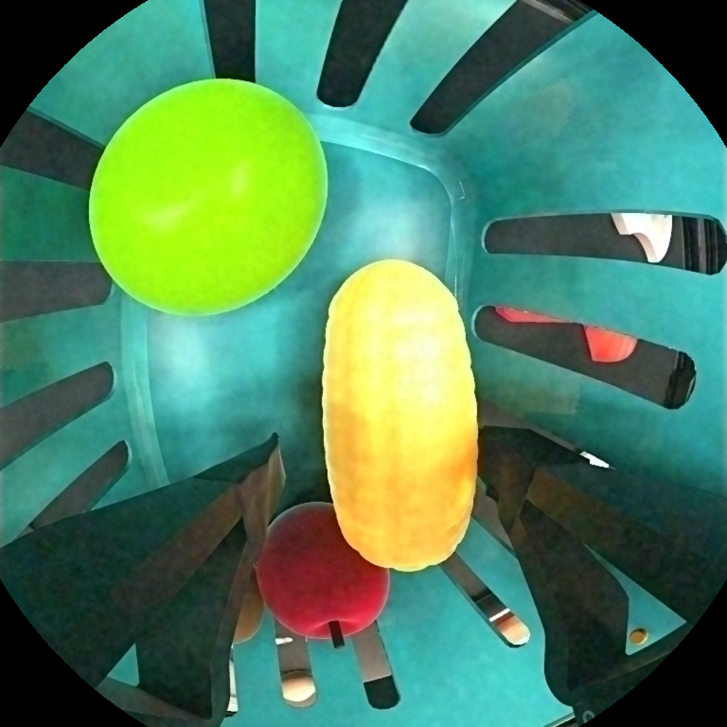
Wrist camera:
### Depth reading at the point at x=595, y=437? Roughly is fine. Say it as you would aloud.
Six centimetres

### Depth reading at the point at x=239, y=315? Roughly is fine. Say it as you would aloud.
Eight centimetres

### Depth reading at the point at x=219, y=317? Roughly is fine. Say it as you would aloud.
Eight centimetres

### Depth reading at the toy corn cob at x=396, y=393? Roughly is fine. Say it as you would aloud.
Five centimetres

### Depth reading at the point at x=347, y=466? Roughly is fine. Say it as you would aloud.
Six centimetres

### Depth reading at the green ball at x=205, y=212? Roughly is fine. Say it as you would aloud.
Four centimetres

